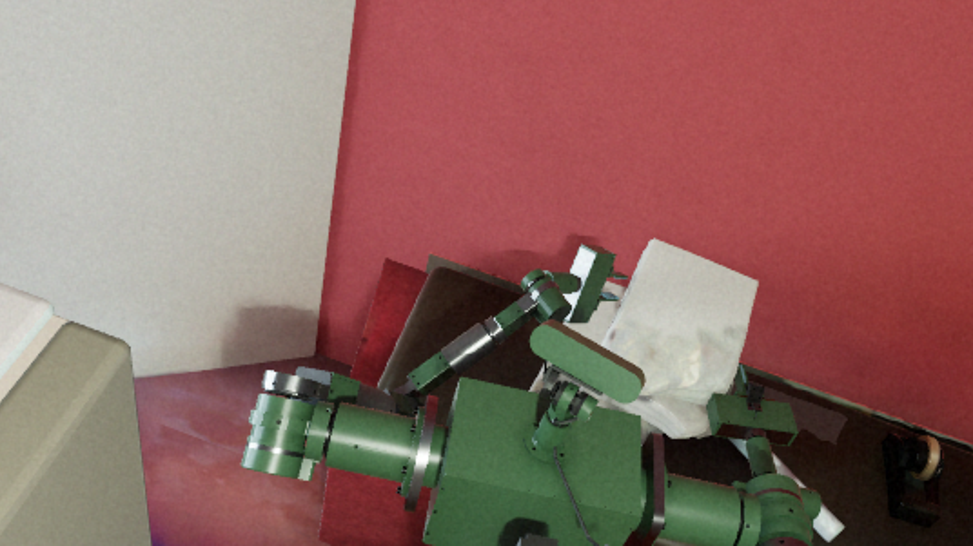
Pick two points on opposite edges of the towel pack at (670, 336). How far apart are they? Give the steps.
True size ~ 25.4 cm
Edges: (615, 313), (738, 364)
Apparent size = sqrt((738 - 615)**2 + (364 - 313)**2) = 133 px
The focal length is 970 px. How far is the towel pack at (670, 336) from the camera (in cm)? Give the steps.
Depth = focal length * true size / apparent size = 970 * 25.4 / 133 = 185.2 cm
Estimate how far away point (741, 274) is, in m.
2.045
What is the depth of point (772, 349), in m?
2.228
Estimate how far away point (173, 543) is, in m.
2.319
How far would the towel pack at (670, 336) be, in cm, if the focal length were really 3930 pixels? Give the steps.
Depth = focal length * true size / apparent size = 3930 * 25.4 / 133 = 750.5 cm
